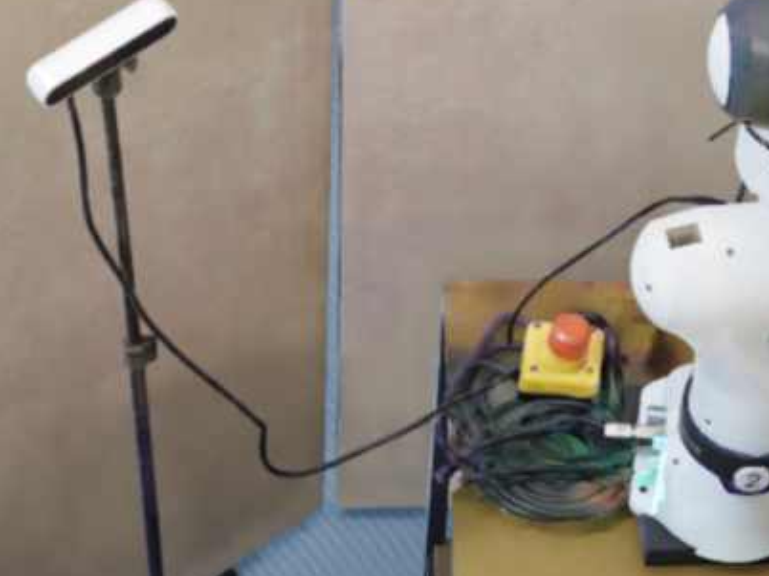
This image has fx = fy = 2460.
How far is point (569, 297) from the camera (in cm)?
253.0
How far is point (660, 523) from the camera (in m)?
2.31
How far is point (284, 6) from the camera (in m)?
2.40
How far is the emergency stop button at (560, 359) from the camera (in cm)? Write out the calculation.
Actual size ≈ 8.8 cm
Edges: (556, 399), (565, 314)
Apparent size = √((565 - 556)² + (399 - 314)²) = 85 px
Depth = focal length · actual size / apparent size = 2460 · 8.8 / 85 = 254.7 cm
